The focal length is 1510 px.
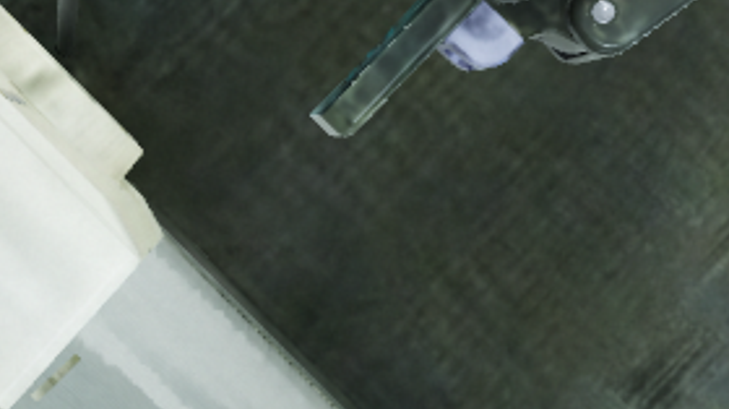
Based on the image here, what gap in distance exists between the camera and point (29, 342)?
0.215 metres

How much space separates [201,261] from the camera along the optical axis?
1.477m

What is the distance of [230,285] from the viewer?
1.487 metres

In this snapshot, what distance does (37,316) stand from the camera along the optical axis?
0.216 m

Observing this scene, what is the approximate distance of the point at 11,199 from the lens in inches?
8.48

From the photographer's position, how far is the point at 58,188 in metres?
0.217

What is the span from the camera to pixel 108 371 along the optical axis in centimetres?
39.8

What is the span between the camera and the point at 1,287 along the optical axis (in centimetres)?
21.5

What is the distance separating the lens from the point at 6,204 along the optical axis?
0.706 ft
